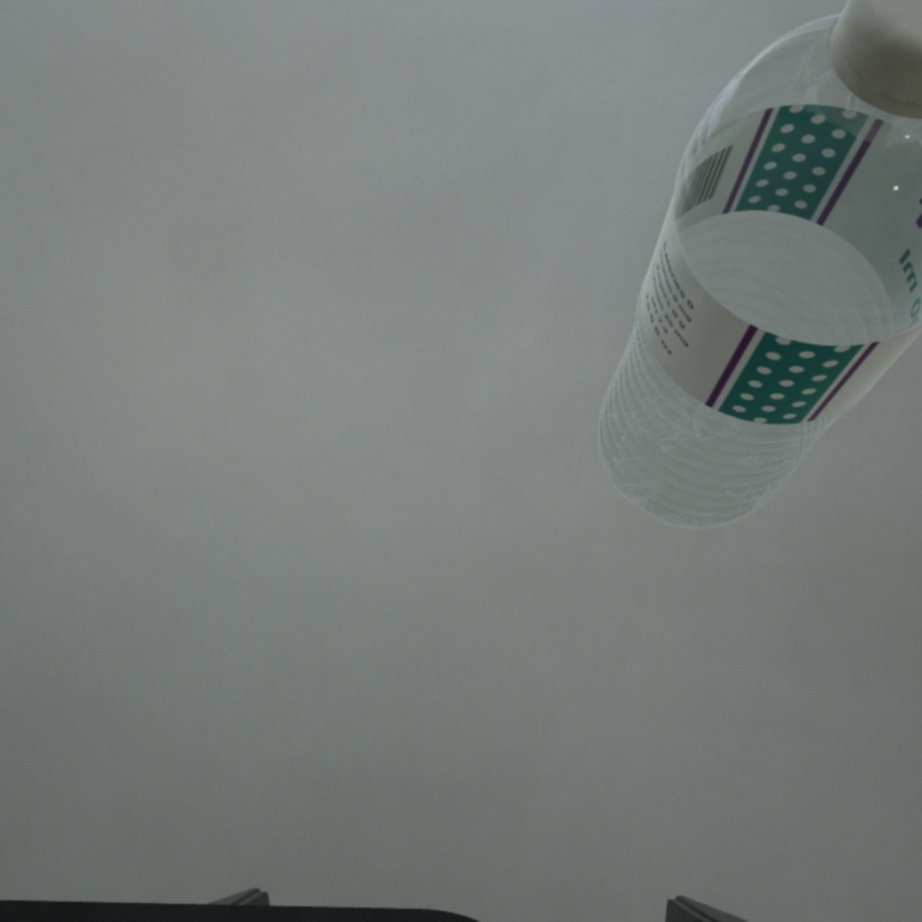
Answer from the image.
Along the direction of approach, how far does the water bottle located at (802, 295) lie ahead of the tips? 8.1 cm
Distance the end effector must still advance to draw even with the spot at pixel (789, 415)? 11.4 cm
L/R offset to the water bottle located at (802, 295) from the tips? right: 6.3 cm
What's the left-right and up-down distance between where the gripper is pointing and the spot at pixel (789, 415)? right: 7.7 cm, up: 4.1 cm
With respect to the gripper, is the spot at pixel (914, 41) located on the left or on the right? right
